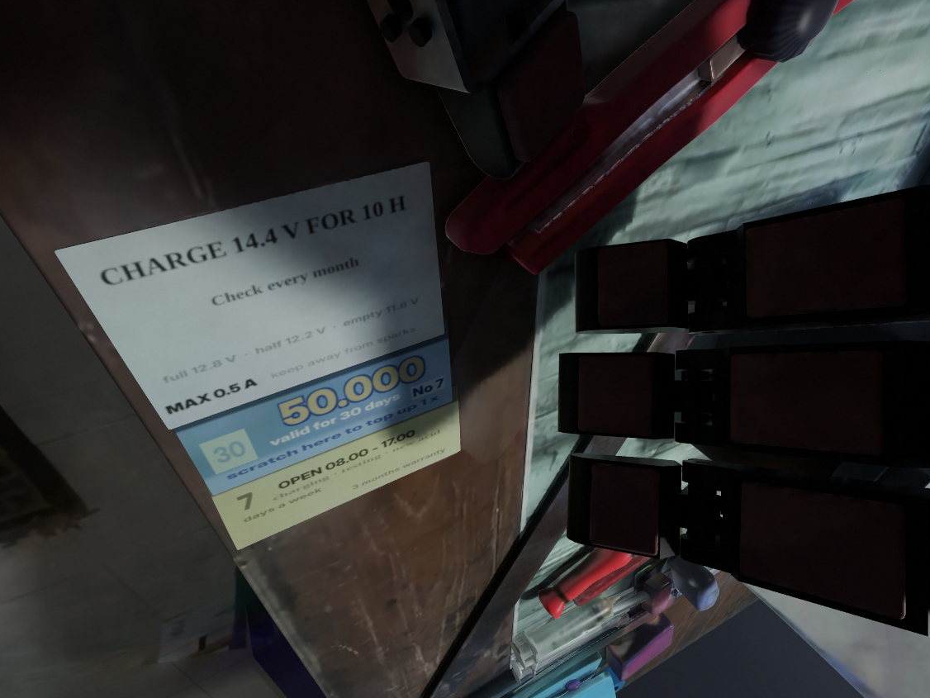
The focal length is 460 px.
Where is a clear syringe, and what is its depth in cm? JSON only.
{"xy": [555, 629], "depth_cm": 33.9}
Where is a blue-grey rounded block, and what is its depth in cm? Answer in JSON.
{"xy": [697, 583], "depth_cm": 37.7}
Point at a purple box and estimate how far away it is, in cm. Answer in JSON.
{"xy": [638, 646], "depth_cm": 45.1}
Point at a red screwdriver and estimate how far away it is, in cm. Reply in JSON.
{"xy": [595, 562], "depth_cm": 29.2}
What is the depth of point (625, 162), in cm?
13.3
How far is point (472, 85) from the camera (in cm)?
8.5
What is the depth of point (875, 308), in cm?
10.5
